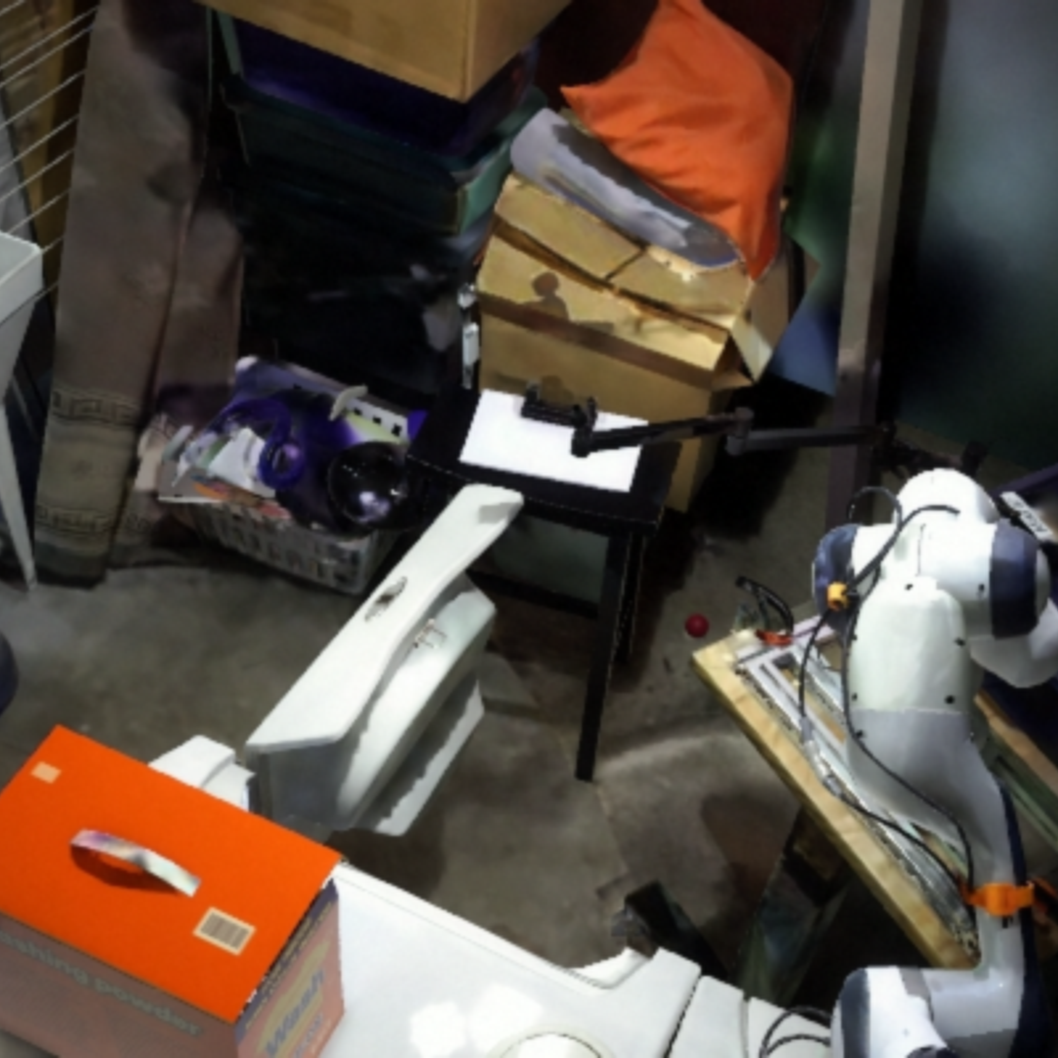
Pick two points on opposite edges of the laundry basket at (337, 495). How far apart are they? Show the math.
Actual size ≈ 44.6 cm
Opposite edges: (263, 568), (332, 378)
Size in the image = √((332 - 263)² + (568 - 378)²) = 202 px
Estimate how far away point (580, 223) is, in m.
2.46
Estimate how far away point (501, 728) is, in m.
2.75
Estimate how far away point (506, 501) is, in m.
1.96
